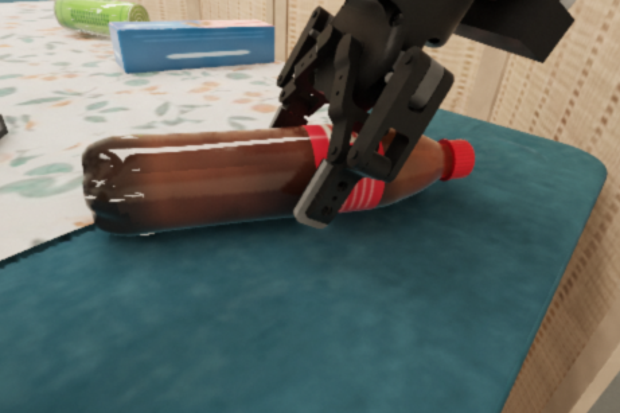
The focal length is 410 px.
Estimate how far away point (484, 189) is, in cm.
33.1
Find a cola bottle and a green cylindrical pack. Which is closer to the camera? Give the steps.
Cola bottle: at (120, 194), depth: about 21.2 cm
Green cylindrical pack: at (86, 18), depth: about 63.3 cm
Comparison: 21.2 < 63.3
Answer: cola bottle
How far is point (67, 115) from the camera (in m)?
0.388
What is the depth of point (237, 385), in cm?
16.9
